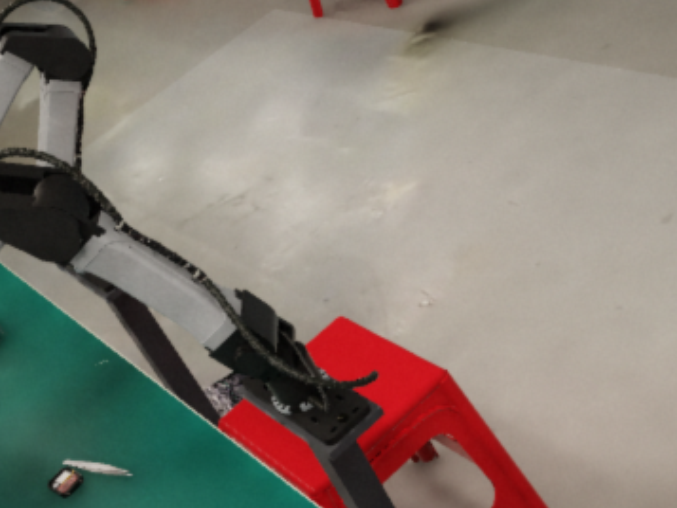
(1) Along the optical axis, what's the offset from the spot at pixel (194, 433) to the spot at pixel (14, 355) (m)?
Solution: 0.33 meters
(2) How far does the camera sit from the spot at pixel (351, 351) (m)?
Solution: 1.87 meters
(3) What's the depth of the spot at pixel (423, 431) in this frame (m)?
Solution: 1.75 meters
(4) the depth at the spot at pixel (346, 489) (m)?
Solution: 1.43 meters
